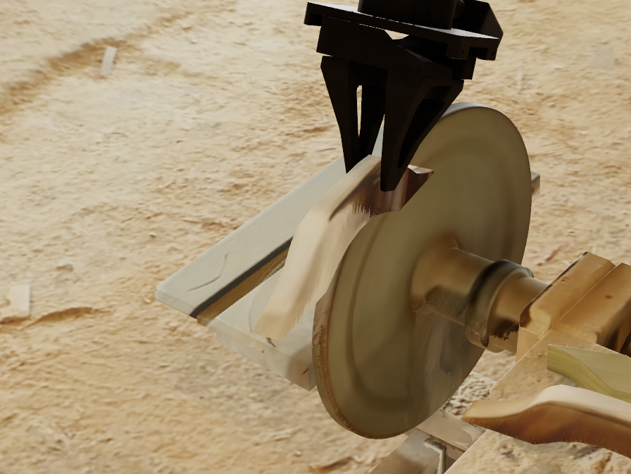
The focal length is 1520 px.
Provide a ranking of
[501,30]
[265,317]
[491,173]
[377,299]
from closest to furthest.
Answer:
[265,317]
[501,30]
[377,299]
[491,173]

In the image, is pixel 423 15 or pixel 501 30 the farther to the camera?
pixel 501 30

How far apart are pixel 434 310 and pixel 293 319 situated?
27.6 cm

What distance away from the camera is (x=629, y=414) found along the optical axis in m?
0.88

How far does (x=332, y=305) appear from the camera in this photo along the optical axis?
40.42 inches

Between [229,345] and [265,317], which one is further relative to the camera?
[229,345]

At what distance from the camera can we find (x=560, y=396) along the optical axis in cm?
89.4

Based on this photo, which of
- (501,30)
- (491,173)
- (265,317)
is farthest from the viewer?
(491,173)

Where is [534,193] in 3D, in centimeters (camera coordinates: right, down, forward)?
(18.0, -3.6, 124.6)

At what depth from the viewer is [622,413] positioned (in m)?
0.88

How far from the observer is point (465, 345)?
47.44 inches

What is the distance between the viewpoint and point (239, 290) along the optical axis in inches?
45.15

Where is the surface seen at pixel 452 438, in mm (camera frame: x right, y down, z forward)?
(107, 158, 1192)

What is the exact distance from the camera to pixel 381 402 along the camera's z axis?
1.13m

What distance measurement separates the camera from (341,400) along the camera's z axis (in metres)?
1.08

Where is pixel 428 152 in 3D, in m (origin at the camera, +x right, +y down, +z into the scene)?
(0.079, -0.059, 1.059)

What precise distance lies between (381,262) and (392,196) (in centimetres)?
14.6

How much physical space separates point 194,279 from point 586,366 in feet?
1.10

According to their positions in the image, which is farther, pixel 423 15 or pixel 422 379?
pixel 422 379

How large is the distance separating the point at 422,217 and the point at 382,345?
99 millimetres

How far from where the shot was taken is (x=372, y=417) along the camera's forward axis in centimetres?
112.0

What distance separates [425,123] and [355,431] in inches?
11.28

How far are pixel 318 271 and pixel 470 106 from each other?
10.66 inches
